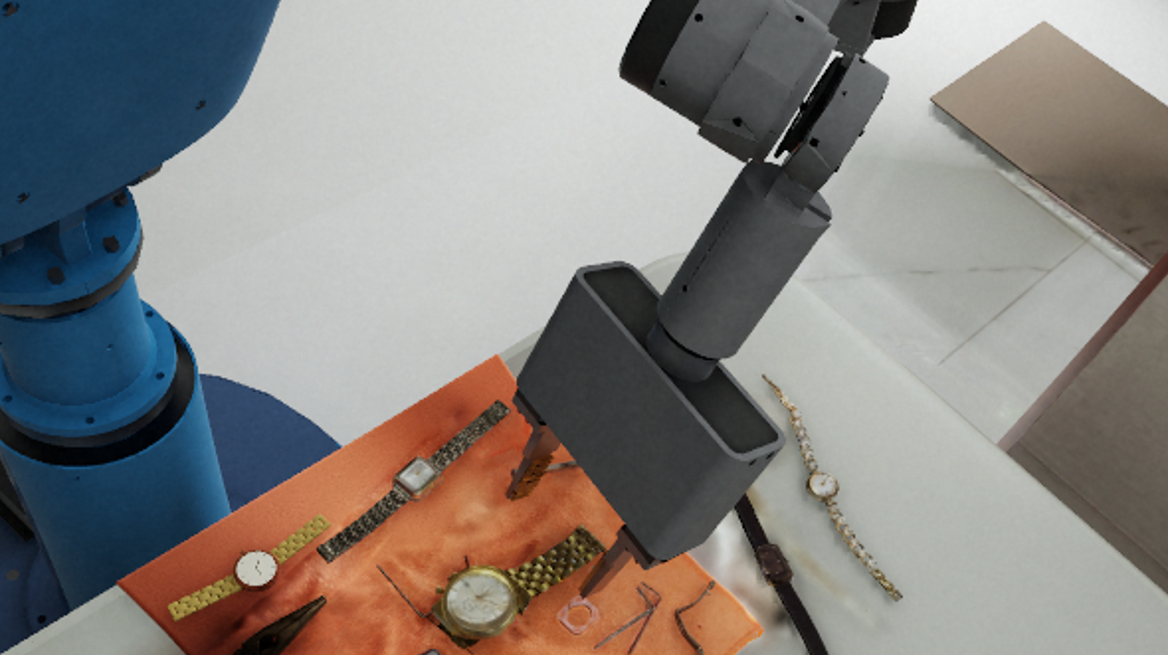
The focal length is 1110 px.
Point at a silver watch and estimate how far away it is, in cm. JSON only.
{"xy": [418, 475], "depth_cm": 72.8}
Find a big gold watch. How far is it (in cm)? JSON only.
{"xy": [487, 592], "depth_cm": 67.4}
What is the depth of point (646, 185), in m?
2.039
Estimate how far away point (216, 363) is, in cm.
166.3
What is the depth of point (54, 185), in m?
0.553
